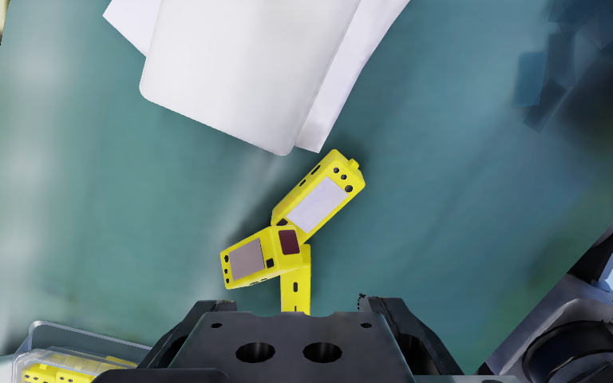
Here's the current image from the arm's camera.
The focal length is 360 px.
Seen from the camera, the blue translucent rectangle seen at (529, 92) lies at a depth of twenty-one centimetres.
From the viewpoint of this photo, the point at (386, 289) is twenty-eight centimetres away.
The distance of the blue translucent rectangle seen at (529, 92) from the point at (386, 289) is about sixteen centimetres.
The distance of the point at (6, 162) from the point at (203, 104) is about seventeen centimetres.
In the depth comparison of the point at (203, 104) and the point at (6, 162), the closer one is the point at (203, 104).
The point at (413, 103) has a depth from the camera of twenty-two centimetres.
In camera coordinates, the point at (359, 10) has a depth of nineteen centimetres.
